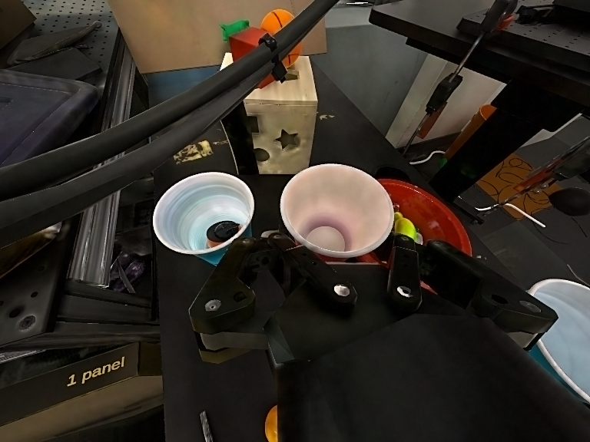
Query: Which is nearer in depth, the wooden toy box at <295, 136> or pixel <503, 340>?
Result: pixel <503, 340>
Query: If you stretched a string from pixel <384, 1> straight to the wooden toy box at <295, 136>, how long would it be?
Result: 112.0 cm
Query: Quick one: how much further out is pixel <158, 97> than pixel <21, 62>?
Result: 15.7 cm
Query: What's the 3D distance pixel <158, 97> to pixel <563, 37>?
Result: 76.0 cm
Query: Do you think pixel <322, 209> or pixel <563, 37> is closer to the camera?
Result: pixel <322, 209>
